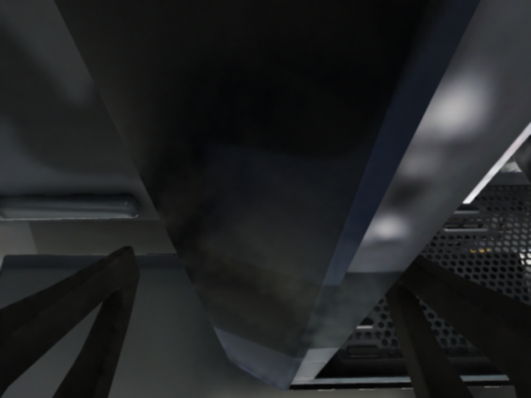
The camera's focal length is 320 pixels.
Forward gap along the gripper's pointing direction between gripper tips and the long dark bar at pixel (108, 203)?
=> 214 mm
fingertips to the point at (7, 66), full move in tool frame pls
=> 185 mm left, 39 mm up, 169 mm forward
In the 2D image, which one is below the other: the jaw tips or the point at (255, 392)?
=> The point at (255, 392)
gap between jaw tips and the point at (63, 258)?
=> 306 mm
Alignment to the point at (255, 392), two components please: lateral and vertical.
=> 5 mm left, 230 mm down
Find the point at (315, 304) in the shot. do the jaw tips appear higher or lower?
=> Higher
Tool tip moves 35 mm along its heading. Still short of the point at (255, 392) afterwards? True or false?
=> True
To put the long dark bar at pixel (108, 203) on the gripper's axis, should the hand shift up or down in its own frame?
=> Down
